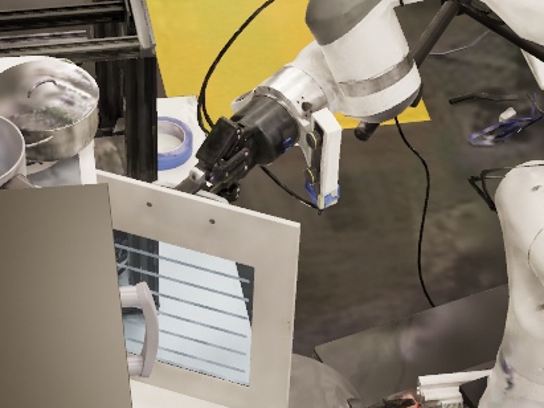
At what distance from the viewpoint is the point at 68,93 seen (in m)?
1.871

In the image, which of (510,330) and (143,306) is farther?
(510,330)

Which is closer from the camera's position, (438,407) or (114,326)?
(114,326)

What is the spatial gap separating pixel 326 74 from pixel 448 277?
1707 millimetres

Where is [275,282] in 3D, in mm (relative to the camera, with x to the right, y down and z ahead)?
(5, 92, 2032)

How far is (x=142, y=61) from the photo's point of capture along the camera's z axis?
6.952 ft

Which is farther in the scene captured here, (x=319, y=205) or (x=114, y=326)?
(x=319, y=205)

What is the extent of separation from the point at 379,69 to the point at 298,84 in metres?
0.105

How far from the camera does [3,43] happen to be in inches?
82.87

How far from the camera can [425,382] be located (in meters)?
2.437

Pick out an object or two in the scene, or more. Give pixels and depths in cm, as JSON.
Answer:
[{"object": "steel pot lid", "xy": [61, 96], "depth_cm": 186.6}, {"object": "blue tape roll", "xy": [183, 153], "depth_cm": 266.0}]

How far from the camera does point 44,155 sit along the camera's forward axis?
185.8 cm

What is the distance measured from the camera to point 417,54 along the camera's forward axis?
256.7 cm

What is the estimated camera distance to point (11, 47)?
6.858 feet

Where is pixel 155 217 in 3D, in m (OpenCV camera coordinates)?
(-0.136, 0.016, 2.032)

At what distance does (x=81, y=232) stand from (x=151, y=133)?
964 millimetres

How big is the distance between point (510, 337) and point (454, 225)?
5.424 ft

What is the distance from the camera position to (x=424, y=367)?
2.531 meters
